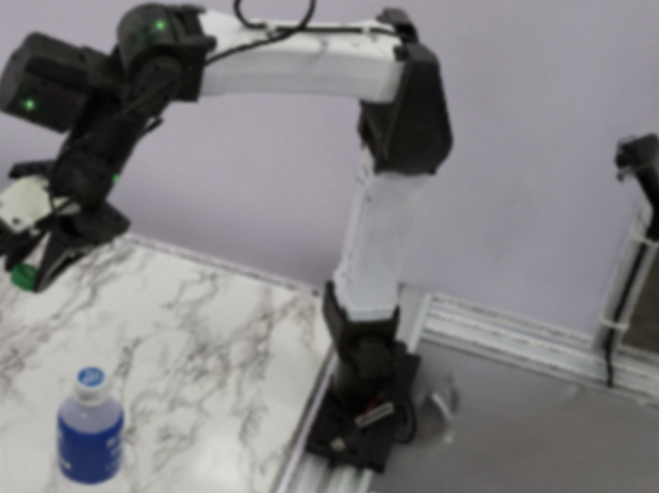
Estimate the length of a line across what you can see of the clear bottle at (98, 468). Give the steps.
Physical span ≈ 6.1 cm
Opposite edges: (57, 468), (123, 468)
Span in the image = 123 - 57 = 66 px
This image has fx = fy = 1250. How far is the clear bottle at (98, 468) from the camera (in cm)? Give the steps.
Depth = focal length · physical span / span in the image = 1250 · 6.1 / 66 = 115.5 cm
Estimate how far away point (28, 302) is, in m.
1.48
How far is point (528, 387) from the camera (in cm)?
146.4
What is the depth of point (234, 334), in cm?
147.6
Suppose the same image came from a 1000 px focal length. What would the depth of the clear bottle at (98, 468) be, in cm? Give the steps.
Depth = focal length · physical span / span in the image = 1000 · 6.1 / 66 = 92.4 cm
